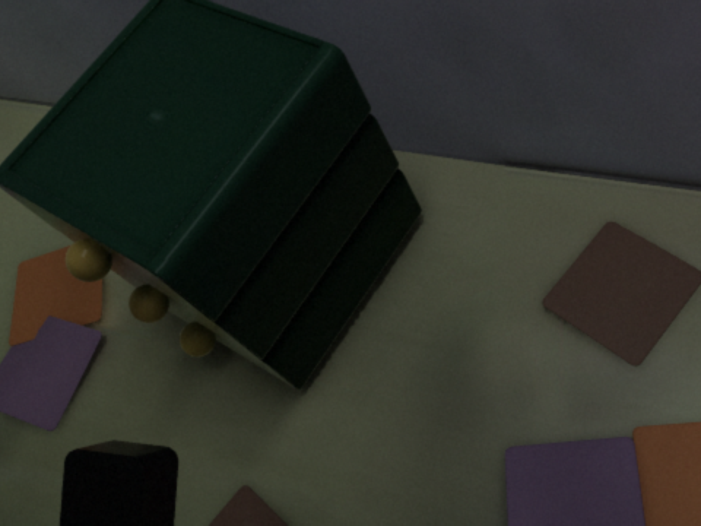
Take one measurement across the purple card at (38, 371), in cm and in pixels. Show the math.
Real size ≈ 9.8 cm
Edge pixels: (16, 417), (64, 320)
Size in the image = sqrt((64 - 16)^2 + (417 - 320)^2) = 108 px
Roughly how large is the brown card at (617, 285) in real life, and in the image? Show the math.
Real size ≈ 9.5 cm
Edge pixels: (577, 258), (671, 321)
Size in the image = sqrt((671 - 577)^2 + (321 - 258)^2) = 113 px
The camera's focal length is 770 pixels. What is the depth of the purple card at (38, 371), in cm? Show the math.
Depth = focal length * real size / size in the image = 770 * 9.8 / 108 = 69.9 cm
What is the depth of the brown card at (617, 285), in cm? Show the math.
Depth = focal length * real size / size in the image = 770 * 9.5 / 113 = 64.7 cm
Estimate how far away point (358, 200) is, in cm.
61.5
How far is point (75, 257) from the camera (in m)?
0.519
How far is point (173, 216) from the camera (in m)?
0.490
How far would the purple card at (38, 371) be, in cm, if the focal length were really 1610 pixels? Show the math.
Depth = focal length * real size / size in the image = 1610 * 9.8 / 108 = 146.1 cm
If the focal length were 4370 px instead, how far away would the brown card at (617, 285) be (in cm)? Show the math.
Depth = focal length * real size / size in the image = 4370 * 9.5 / 113 = 367.4 cm
